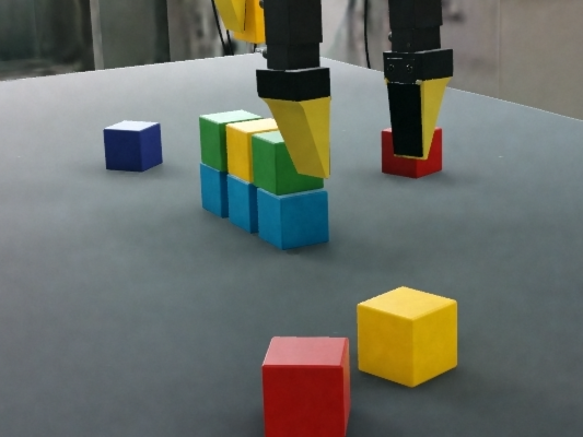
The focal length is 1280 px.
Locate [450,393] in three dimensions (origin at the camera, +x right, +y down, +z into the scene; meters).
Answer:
(0.064, 0.070, 0.513)

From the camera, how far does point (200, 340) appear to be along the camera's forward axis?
0.580m

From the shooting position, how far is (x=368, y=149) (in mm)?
944

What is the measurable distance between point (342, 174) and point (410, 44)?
30.2 cm

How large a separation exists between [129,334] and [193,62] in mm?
816

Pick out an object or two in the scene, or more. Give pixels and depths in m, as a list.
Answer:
- blue cube (295,231): 0.707 m
- yellow cube (418,337): 0.515 m
- red cube (307,408): 0.472 m
- blue-violet cube (127,139): 0.894 m

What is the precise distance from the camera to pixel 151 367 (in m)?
0.551

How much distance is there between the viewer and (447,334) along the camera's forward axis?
0.530 metres

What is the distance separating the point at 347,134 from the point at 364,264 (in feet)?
1.079

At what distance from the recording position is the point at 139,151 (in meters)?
0.892

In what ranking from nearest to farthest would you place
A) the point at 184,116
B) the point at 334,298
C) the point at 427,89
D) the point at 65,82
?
the point at 427,89 < the point at 334,298 < the point at 184,116 < the point at 65,82

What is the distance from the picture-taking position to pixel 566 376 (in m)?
0.525

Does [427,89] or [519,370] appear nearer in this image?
[519,370]

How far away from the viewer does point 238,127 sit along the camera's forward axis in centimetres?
74.0

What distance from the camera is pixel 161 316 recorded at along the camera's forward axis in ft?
2.009

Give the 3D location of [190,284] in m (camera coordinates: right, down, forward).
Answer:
(-0.052, 0.034, 0.657)

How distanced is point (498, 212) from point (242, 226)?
154mm

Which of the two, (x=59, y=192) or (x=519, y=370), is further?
(x=59, y=192)
